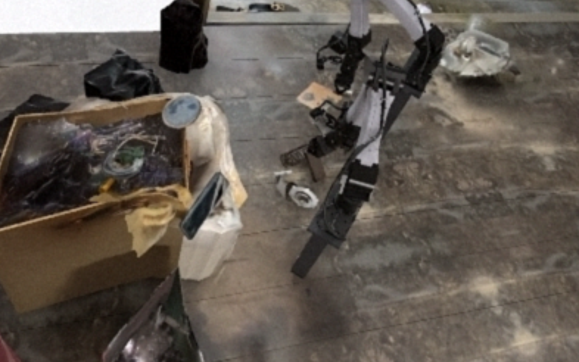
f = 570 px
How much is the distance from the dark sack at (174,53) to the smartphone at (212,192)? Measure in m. Around 0.9 meters.
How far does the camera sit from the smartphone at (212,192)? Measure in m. Its depth is about 1.4 meters.
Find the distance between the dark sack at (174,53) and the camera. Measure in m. 2.1 meters.
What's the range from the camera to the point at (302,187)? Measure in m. Depth: 2.1 meters.
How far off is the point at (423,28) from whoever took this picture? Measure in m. The depth is 1.7 meters.
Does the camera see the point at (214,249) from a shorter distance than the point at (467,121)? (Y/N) Y
